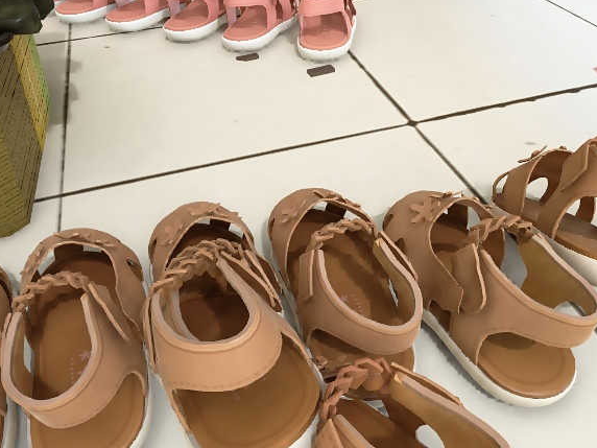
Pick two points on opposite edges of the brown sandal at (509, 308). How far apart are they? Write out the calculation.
Real size ≈ 13.2 cm
Opposite edges: (403, 197), (575, 376)
Size in pixels = √((575 − 403)² + (376 − 197)²) = 248 px
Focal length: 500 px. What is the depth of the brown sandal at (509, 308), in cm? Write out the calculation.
Depth = focal length × real size / size in pixels = 500 × 13.2 / 248 = 26.6 cm
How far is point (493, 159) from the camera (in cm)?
40.9
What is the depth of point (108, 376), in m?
0.21
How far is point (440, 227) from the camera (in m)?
0.33
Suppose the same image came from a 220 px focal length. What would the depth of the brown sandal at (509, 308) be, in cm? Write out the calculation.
Depth = focal length × real size / size in pixels = 220 × 13.2 / 248 = 11.7 cm
